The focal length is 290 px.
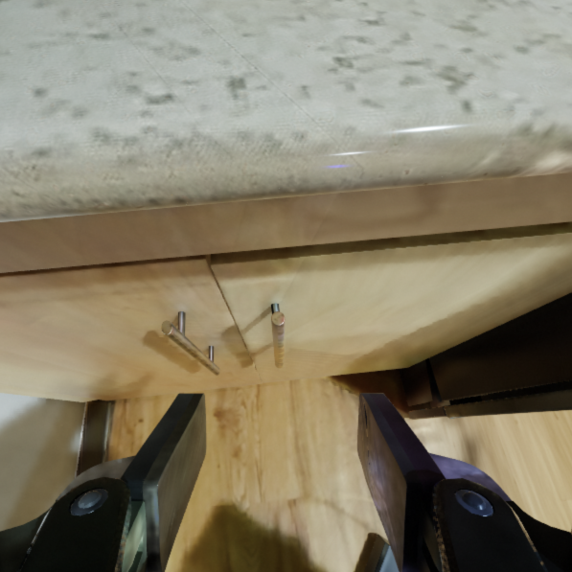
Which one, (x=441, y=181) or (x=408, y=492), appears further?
(x=441, y=181)

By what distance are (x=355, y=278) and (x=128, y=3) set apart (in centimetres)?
20.8

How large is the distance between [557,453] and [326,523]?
672 millimetres

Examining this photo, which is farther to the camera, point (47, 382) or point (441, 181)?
point (47, 382)

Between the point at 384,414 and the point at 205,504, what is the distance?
2.910 feet

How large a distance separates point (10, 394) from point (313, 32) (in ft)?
2.432

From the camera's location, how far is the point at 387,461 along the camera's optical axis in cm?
6.4

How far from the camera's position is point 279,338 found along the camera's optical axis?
0.273 m

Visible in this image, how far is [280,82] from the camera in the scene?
0.097m

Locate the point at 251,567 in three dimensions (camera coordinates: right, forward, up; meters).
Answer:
(-0.084, 0.683, -0.693)

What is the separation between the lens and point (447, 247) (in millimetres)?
222

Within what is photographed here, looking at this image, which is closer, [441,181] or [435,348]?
[441,181]

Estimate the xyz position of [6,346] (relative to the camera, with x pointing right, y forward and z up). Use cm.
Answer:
(-30.0, 30.8, -6.7)

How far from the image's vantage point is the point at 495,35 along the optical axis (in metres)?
0.110

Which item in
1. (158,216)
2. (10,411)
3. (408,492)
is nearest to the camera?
(408,492)

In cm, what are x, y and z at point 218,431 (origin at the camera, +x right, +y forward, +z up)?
(-19.1, 81.4, -42.1)

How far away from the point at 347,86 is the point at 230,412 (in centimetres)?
87.9

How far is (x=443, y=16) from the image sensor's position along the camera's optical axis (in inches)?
4.56

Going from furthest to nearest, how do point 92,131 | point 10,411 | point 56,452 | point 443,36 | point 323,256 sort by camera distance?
point 56,452 > point 10,411 > point 323,256 > point 443,36 > point 92,131

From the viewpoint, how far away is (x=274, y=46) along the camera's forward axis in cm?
10.6

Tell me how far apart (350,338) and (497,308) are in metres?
0.193

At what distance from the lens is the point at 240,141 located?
0.088 metres

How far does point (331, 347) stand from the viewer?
475mm
